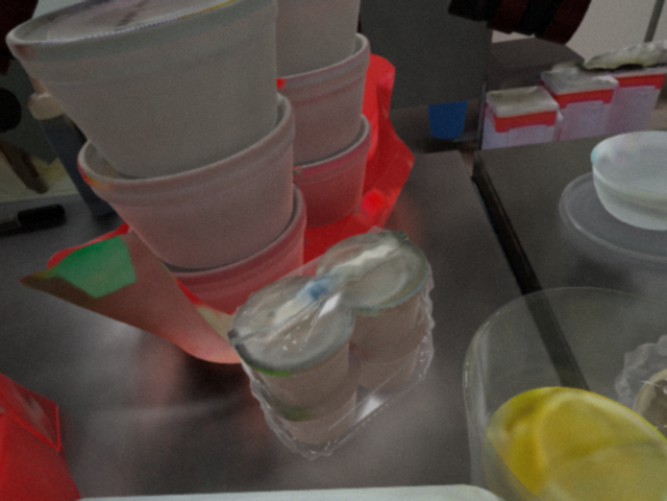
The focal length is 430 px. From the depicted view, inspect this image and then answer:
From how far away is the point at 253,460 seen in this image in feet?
0.90

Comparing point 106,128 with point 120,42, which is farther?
point 106,128

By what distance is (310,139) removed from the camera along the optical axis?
1.240 feet

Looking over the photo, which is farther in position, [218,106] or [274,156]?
[274,156]

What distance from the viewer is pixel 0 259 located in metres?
0.49

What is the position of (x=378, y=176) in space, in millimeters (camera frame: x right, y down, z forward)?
(52, -84, 499)

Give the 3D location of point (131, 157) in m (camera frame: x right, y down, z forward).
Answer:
(-0.110, -0.051, 0.238)

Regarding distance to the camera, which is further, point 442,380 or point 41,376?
point 41,376

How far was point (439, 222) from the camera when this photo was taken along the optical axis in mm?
431

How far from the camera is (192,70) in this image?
0.21m

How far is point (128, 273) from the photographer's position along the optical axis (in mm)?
281

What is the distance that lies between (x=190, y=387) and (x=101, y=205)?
0.999ft

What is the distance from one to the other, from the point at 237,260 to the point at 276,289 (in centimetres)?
6.2

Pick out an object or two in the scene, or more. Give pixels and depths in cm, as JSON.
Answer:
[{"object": "plastic bag", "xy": [140, 296], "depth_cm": 29.6}]

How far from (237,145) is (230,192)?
0.03m

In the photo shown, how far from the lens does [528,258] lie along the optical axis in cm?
37.7

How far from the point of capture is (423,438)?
0.889 ft

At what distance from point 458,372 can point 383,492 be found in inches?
7.05
